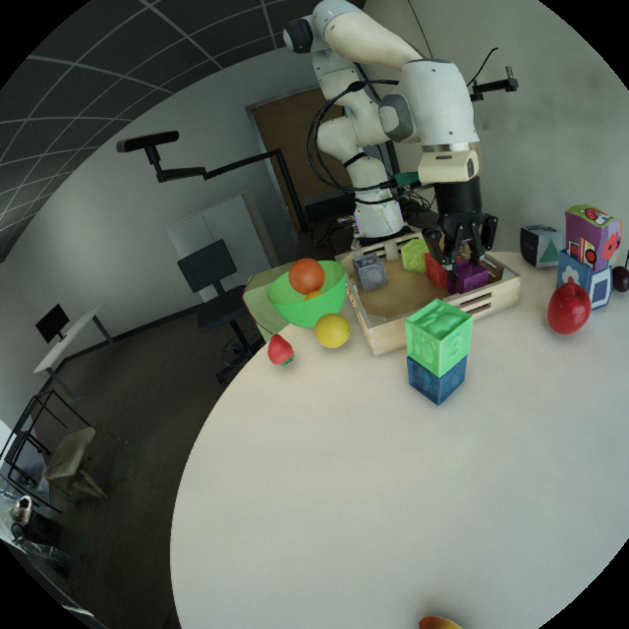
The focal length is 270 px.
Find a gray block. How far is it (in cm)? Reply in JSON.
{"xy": [364, 267], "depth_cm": 51.2}
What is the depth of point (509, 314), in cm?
35.9
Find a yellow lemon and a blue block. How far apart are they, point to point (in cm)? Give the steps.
Yellow lemon: pixel (335, 330), depth ≈ 40.6 cm
Blue block: pixel (430, 389), depth ≈ 29.2 cm
Difference in the image plane ≈ 12.7 cm
Depth difference = 40.6 - 29.2 = 11.4 cm
Distance = sqrt(difference in the image plane^2 + depth difference^2) = sqrt(12.7^2 + 11.4^2) = 17.1 cm
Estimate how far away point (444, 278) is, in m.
0.461
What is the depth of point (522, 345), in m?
0.304
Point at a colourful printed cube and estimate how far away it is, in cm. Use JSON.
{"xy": [600, 239], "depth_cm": 21.3}
